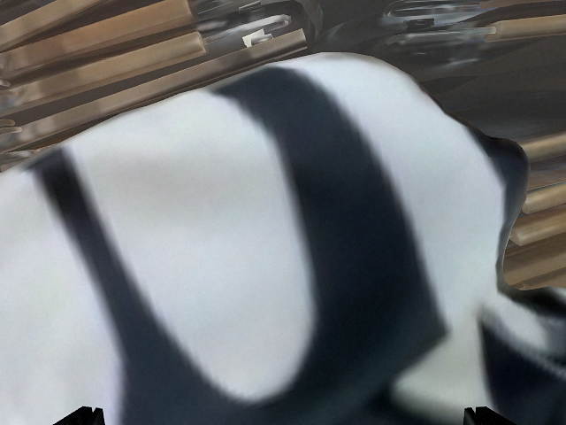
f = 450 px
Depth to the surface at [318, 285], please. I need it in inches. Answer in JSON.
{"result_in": 4.6}
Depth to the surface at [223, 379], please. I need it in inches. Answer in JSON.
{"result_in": 5.0}
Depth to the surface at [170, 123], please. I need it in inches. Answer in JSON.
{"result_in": 4.6}
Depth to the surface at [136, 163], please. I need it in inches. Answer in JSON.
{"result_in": 4.5}
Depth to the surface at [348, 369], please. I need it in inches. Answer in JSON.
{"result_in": 4.9}
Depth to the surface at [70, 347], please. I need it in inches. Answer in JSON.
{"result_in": 5.0}
